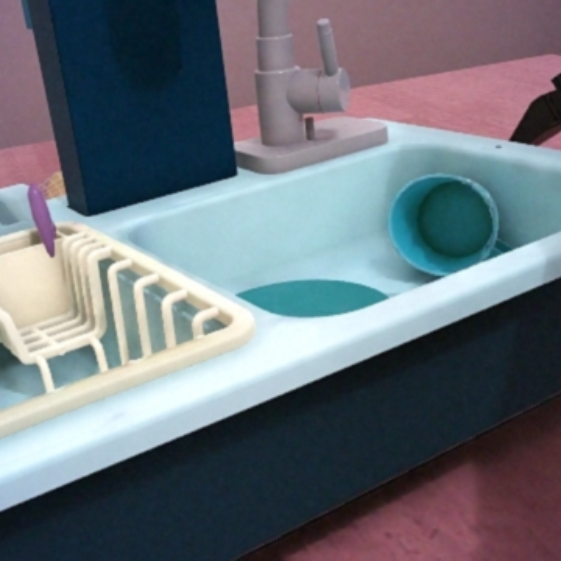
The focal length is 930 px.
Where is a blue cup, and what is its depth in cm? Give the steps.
Position in the image: (440, 231)
Edge pixels: (392, 243), (495, 202)
Size in the image = √((495 − 392)² + (243 − 202)²) = 111 px
Real size ≈ 5.7 cm
Distance = focal length × real size ÷ size in the image = 930 × 5.7 ÷ 111 = 47.8 cm
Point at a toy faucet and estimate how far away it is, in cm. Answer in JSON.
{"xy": [301, 150], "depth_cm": 52.8}
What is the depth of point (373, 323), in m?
0.329
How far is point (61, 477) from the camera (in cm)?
27.3
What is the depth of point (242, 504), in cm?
33.2
